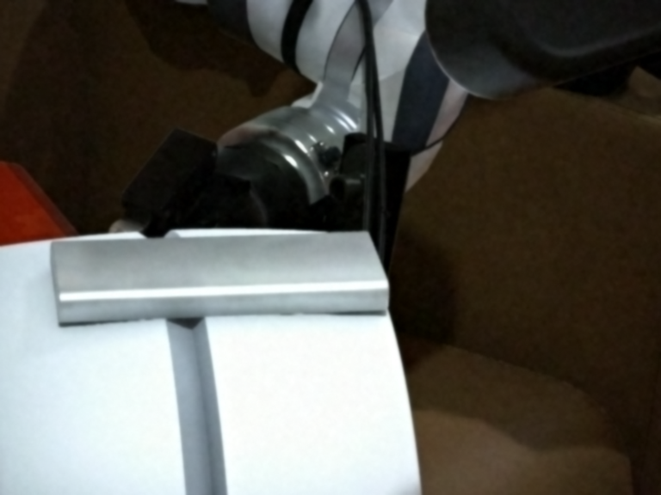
Input: I need the actual distance from the silver rectangular bar at pixel (x=105, y=274) to point (x=228, y=370), not the on-screen one. (Unit: cm) A rough figure will do. Spell it out.
Output: Four centimetres
Input: So how far away from us is the silver rectangular bar at pixel (x=105, y=274) in this picture (cm)? A rough figure will do. Spell it out.
Output: Fifty-five centimetres
Input: I want the one farther from the camera, point (x=228, y=370) or point (x=299, y=10).
Output: Point (x=299, y=10)
Input: Please tell me the depth of point (x=41, y=391) as seen from the camera. (Unit: cm) A rough figure will do. Spell it out.
Output: Fifty-three centimetres
Input: How much more depth does point (x=213, y=156) have than point (x=353, y=326) (cm)? A rough figure will do. Spell it out.
Output: Fifty-eight centimetres
